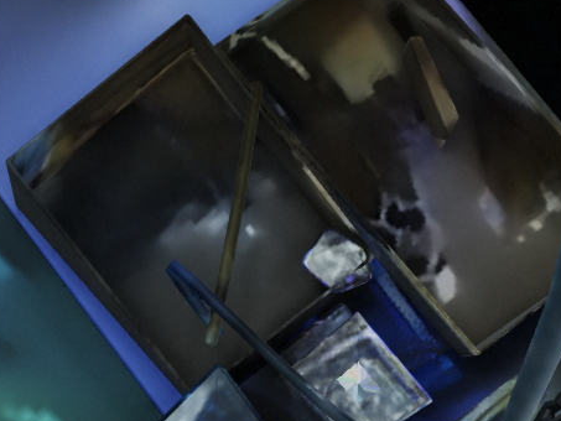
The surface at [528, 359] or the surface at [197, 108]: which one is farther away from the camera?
the surface at [197, 108]
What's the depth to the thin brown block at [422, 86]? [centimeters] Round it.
119 cm
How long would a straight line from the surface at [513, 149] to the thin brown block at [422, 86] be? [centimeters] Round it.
9 cm
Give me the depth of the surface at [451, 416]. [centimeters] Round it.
116 cm
